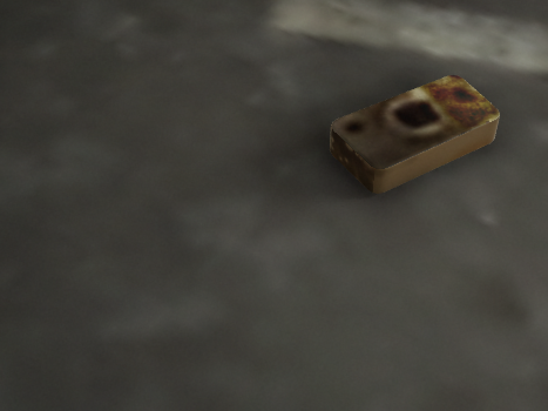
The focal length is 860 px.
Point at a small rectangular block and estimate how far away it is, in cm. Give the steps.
Location: (385, 140)
Opposite edges: (341, 163), (490, 103)
Size in pixels = √((490 − 341)² + (163 − 103)²) = 161 px
Actual size ≈ 4.1 cm
Distance from the camera = focal length × actual size / size in pixels = 860 × 4.1 / 161 = 21.9 cm
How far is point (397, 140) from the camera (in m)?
0.202
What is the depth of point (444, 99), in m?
0.214
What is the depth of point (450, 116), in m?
0.210
